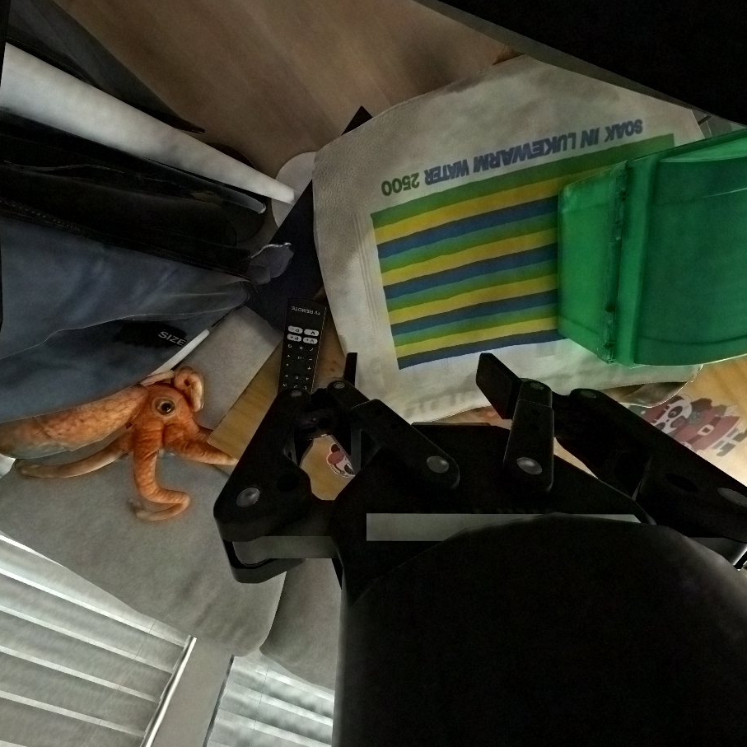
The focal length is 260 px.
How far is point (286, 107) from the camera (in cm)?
95.7
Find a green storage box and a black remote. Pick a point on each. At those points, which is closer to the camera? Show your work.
Green storage box: pixel (702, 254), depth ≈ 14.4 cm
Black remote: pixel (310, 330), depth ≈ 25.8 cm
Depths: 14.4 < 25.8
Answer: green storage box
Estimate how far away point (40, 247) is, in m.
0.143
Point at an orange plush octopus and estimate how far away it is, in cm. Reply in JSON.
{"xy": [149, 426], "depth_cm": 72.6}
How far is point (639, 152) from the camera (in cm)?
20.9
